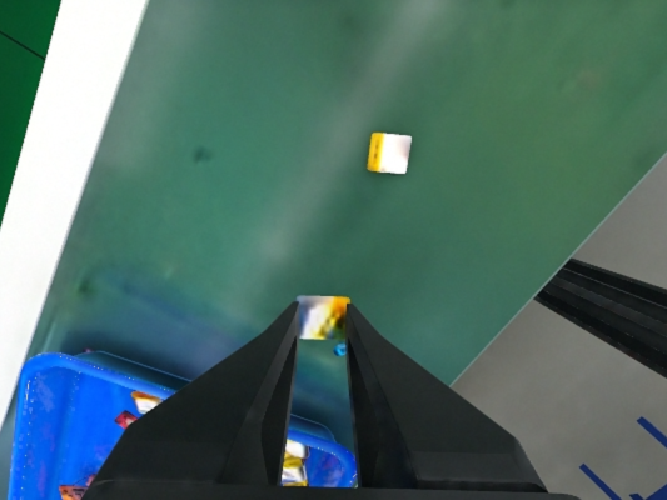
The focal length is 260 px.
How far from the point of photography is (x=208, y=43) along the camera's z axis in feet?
0.466

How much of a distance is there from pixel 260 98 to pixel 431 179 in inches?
4.51

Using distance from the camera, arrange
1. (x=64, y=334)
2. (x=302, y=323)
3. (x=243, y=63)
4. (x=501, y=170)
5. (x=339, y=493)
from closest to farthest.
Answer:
(x=339, y=493) < (x=302, y=323) < (x=243, y=63) < (x=501, y=170) < (x=64, y=334)

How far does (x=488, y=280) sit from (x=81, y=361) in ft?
0.917

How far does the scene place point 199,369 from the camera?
0.658 feet

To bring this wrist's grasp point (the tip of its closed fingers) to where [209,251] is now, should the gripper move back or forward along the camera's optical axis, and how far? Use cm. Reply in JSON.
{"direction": "forward", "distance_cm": 5.8}

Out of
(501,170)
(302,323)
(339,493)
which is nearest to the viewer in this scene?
(339,493)

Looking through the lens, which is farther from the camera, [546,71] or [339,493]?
[546,71]

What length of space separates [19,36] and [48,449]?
0.296 meters

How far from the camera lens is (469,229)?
0.176 metres

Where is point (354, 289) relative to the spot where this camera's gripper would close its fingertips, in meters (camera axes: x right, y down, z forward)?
(0.020, -0.001, 0.069)

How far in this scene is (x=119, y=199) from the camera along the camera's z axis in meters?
0.163

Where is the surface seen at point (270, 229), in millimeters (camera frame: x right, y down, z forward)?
(-43, -14, 172)

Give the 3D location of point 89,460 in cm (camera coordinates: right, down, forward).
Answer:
(-21.9, 18.8, 22.1)

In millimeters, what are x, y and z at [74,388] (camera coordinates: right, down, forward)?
(-208, 110, 197)

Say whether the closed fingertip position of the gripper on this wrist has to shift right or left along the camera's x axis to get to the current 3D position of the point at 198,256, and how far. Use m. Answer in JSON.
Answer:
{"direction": "left", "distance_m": 0.089}

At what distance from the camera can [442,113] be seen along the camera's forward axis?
15.6cm

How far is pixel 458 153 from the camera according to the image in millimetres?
163

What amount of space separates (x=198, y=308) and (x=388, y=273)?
14.0 centimetres

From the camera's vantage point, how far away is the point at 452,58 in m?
0.149

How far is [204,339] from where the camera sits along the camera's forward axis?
193 millimetres

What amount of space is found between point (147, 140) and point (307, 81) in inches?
4.11

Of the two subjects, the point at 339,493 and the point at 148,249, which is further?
the point at 148,249

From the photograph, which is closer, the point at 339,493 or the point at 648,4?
the point at 339,493

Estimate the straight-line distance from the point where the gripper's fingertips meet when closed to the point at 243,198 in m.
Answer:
0.096

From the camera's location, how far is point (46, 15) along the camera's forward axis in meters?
0.137
